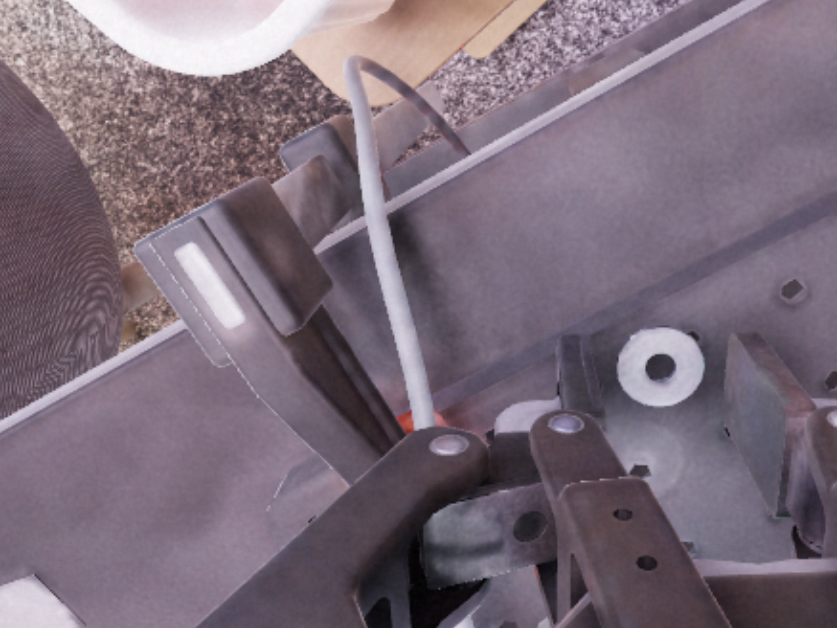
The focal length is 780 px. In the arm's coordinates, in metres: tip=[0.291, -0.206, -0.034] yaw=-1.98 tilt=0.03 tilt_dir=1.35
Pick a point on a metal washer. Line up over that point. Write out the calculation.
Metal washer: at (690, 357)
Spot straight below the gripper: (652, 357)
Error right in the picture ≈ 0.009 m
Error up in the picture ≈ 0.000 m
Picture right, in the arm's axes = (cos(yaw), sin(yaw)) = (cos(-1.98), sin(-1.98)) = (-0.398, -0.917)
Picture up, in the arm's axes = (-sin(yaw), cos(yaw)) = (0.917, -0.398)
Move = error right * picture right + error up * picture up = 0.009 * (-0.398, -0.917) + 0.000 * (0.917, -0.398) = (-0.004, -0.008) m
New position = tip + move = (0.291, -0.206) + (-0.004, -0.008) = (0.287, -0.214) m
Length of the move = sqrt((-0.004)^2 + (-0.008)^2) = 0.009 m
Already lined up (within 0.02 m)? 0.009 < 0.02, so yes
